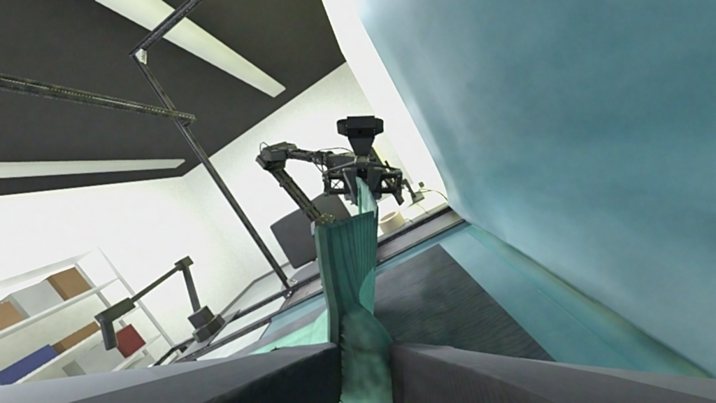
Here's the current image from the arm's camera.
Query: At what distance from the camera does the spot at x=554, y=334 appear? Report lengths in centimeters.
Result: Close to 27.3 cm.
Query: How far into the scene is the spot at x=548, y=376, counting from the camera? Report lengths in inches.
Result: I'd say 0.8 in.
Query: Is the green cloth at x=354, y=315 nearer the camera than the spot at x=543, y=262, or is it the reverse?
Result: The closer one is the green cloth at x=354, y=315.
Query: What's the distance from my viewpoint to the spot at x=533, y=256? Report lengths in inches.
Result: Somewhere near 15.2 in.
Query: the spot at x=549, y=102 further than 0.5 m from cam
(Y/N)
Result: N.
